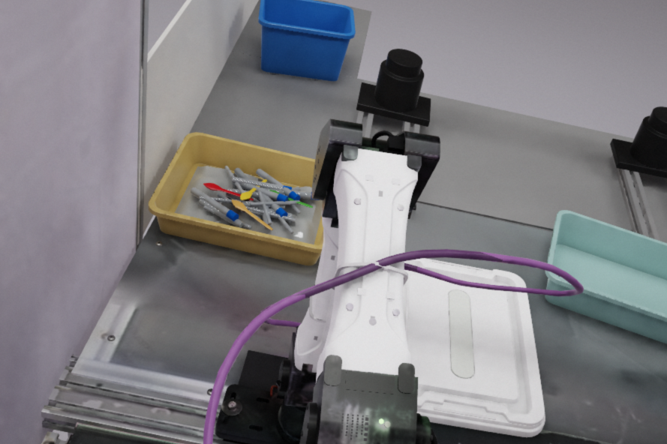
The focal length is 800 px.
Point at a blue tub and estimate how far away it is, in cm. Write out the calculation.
Pixel: (307, 42)
Edges: (261, 31), (348, 44)
Span in pixels = √((348 − 261)² + (44 − 31)²) = 88 px
Actual span ≈ 17.1 cm
Distance = focal length × actual span / span in pixels = 800 × 17.1 / 88 = 155.5 cm
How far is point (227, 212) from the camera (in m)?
1.182
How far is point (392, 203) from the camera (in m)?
0.614
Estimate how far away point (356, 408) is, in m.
0.538
